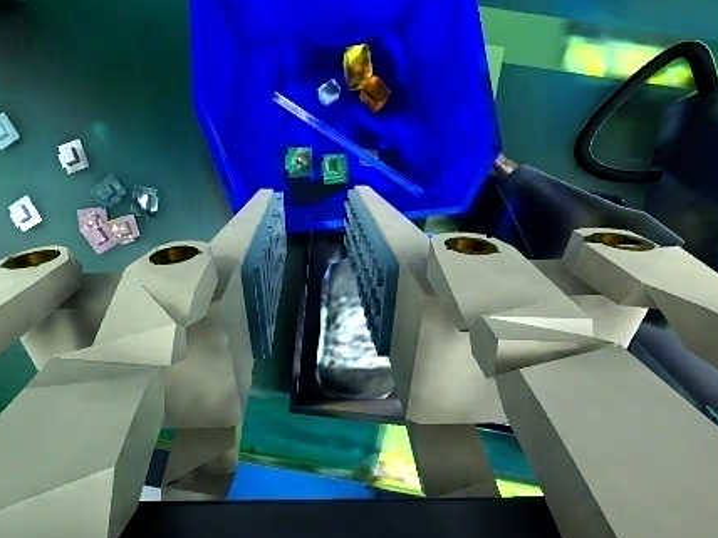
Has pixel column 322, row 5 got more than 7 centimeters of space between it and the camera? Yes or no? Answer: yes
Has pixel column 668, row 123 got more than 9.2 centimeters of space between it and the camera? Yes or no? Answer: yes
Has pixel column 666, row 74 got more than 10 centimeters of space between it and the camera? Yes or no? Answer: yes
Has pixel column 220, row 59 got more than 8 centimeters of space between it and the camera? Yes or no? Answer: yes
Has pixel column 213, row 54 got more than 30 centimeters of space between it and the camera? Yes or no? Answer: no
